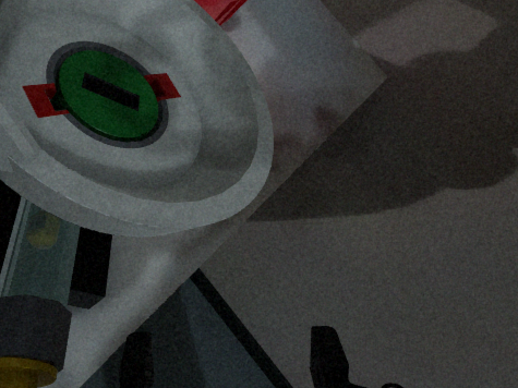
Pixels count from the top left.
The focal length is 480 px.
* **end effector lateral offset to the surface at 50,15 (inches):** left by 3
* **axial distance tip to the surface at 125,65 (inches):** 3
* **sensor-to-surface at 50,15 distance (inches):** 8
* **the surface at 231,113 separation from fingertips (inches):** 4
* **gripper-frame in-plane end effector move to the surface at 125,65 (inches):** left by 2, up by 3
